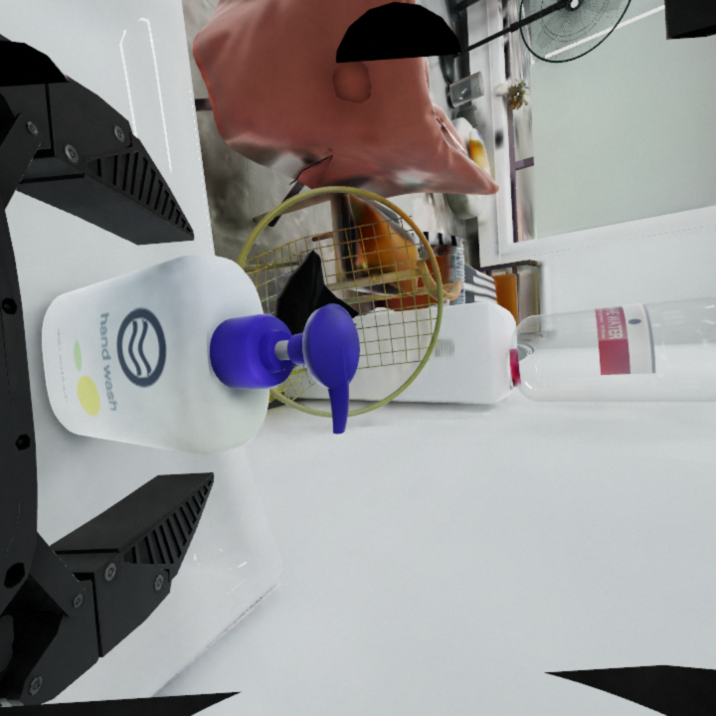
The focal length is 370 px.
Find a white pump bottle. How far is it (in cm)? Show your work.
Location: (103, 372)
Endpoints: (147, 267), (161, 448)
Size in the image = sqrt((161 - 147)^2 + (448 - 267)^2) = 182 px
Actual size: about 8.3 cm
Distance from the camera = focal length * actual size / size in the image = 370 * 8.3 / 182 = 16.9 cm
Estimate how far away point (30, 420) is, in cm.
6.9
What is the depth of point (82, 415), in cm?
20.7
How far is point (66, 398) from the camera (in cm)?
21.3
